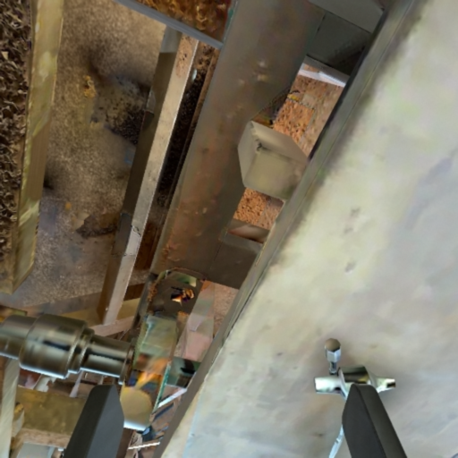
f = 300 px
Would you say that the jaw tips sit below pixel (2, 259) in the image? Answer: yes
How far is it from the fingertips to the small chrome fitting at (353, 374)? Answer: roughly 137 mm
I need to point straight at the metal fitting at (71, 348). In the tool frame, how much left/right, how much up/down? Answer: 145 mm left / 134 mm down
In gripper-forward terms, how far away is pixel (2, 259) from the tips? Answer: roughly 163 mm
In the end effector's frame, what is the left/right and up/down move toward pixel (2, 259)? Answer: 206 mm left / 61 mm down
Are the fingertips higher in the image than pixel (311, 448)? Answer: yes
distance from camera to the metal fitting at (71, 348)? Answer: roughly 277 mm
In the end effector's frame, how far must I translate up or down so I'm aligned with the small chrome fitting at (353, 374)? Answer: 88 mm down
